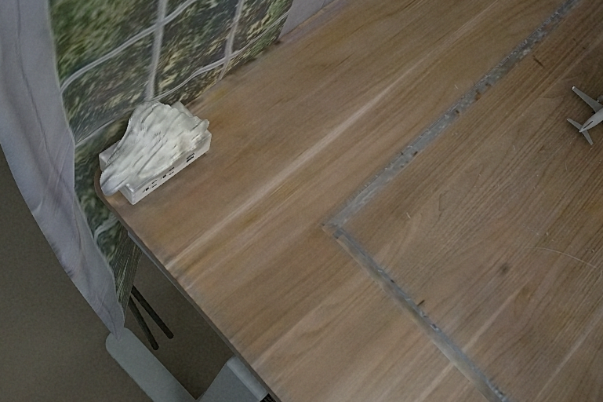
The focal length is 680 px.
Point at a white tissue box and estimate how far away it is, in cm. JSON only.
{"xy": [196, 151], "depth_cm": 94.0}
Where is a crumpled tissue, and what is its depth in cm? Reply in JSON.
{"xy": [140, 148], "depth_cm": 89.7}
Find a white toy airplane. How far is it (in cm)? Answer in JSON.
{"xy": [596, 118], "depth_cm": 109.9}
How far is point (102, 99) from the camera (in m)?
0.807
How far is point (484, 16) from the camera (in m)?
1.184
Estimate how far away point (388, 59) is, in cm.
110.7
